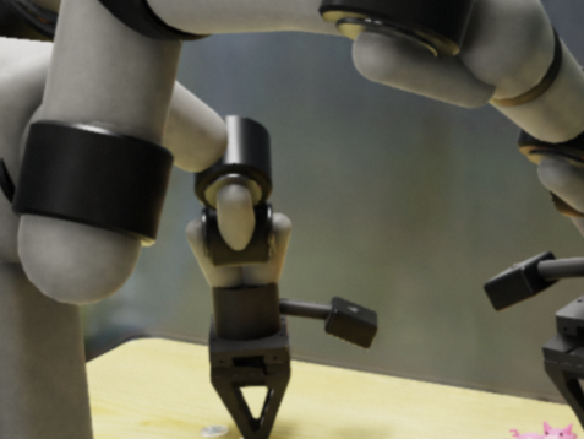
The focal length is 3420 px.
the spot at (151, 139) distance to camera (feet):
7.3
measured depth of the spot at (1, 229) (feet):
7.4
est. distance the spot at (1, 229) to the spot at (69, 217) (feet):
0.3
